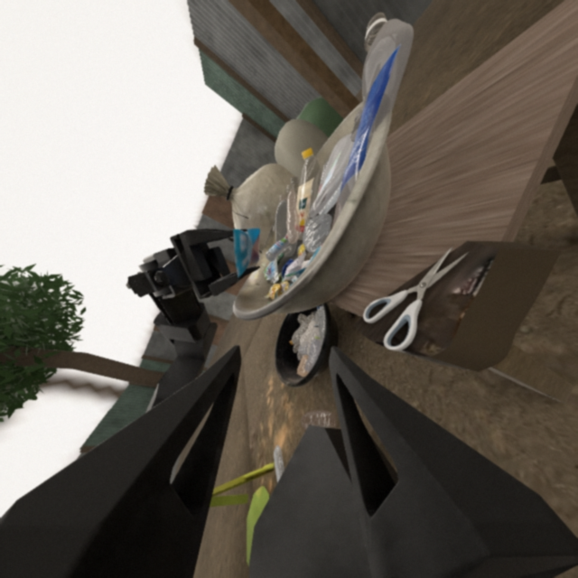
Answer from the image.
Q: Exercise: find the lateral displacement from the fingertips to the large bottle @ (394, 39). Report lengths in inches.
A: 5.0 inches to the right
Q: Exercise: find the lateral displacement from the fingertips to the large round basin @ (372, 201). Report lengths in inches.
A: 4.5 inches to the right
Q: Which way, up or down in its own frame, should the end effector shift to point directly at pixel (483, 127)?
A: up
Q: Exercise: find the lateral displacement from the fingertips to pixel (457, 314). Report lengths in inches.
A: 6.2 inches to the right
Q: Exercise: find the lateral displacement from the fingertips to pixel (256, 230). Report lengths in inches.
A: 1.8 inches to the left
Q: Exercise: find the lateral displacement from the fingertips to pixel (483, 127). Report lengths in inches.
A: 10.4 inches to the right
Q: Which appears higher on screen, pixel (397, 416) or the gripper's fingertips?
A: the gripper's fingertips
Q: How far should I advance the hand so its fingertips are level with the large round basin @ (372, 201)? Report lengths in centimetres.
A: 17.0 centimetres
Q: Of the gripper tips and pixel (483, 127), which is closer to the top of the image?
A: pixel (483, 127)
